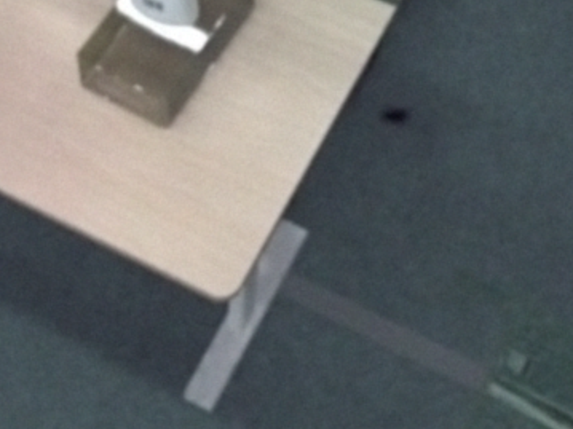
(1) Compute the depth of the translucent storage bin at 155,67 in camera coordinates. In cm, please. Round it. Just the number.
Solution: 143
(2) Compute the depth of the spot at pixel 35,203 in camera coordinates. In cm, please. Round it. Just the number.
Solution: 141
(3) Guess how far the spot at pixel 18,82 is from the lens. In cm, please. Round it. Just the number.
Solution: 149
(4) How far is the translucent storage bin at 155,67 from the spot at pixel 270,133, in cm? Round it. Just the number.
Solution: 19
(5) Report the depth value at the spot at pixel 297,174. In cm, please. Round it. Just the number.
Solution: 145
